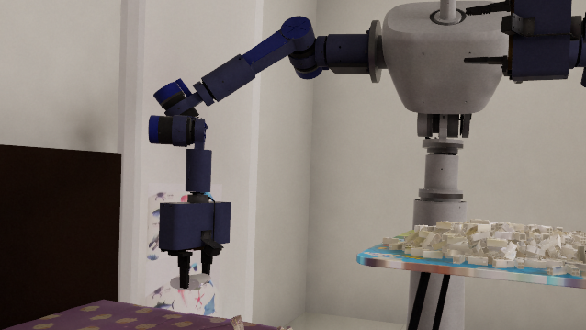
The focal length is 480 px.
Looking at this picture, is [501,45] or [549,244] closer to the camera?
[549,244]

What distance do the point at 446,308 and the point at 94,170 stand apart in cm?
108.6

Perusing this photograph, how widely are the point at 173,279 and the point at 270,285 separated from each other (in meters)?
1.655

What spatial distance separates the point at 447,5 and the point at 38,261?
3.967ft

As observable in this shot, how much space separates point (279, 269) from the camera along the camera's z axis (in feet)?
8.685

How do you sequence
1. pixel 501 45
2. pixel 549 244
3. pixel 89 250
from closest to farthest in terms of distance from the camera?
pixel 549 244
pixel 501 45
pixel 89 250

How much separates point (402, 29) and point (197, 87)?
1.763ft

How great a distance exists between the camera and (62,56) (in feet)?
4.557

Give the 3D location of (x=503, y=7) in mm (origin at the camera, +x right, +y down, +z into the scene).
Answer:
(341, -254, 749)

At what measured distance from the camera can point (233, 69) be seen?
50.03 inches

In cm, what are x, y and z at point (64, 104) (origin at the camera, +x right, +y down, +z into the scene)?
(-60.3, -15.9, 139.5)

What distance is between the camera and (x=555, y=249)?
2.005 ft

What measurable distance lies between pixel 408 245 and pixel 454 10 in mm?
720

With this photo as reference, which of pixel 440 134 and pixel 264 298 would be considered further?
pixel 264 298

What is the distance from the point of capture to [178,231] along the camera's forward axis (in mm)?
887

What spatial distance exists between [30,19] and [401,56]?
92.6 cm

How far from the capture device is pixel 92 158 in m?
1.454

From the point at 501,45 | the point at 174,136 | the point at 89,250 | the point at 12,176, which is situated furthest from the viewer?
the point at 89,250

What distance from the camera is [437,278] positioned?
1.328 meters

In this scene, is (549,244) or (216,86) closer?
(549,244)

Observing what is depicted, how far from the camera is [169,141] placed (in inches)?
36.99

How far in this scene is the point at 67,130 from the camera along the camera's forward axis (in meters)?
1.404

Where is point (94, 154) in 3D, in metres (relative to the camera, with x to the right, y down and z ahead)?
(-0.556, -0.025, 1.460)
